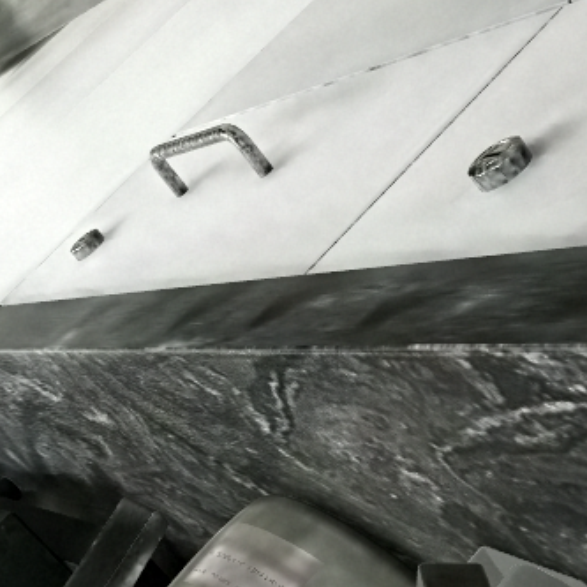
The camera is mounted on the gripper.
[request] hey which is further back, the spot at column 2, row 362 or the spot at column 141, row 557
Answer in JSON.
[reply] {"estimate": "spot at column 2, row 362"}
[request] which one closer to camera, the spot at column 462, row 281 or the spot at column 39, row 385? Answer in JSON.
[reply] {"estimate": "spot at column 462, row 281"}
[request] Please report the distance between the lens and the spot at column 106, row 157. In cm, please. Answer in JSON.
[reply] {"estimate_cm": 107.0}
[request] What is the depth value of the spot at column 224, row 7 in cm? Answer in JSON.
[reply] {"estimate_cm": 127.7}
[request] Estimate depth: the spot at column 187, row 385. In cm, please. Answer in JSON.
[reply] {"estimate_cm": 56.9}
[request] How far is the spot at column 2, row 362 away from the spot at column 106, row 157 in cm? Answer in JSON.
[reply] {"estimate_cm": 33.2}
[request] Could you tell me how far apart the spot at column 141, row 557 and the spot at column 187, row 385 really are in cm? Answer in JSON.
[reply] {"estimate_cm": 8.1}
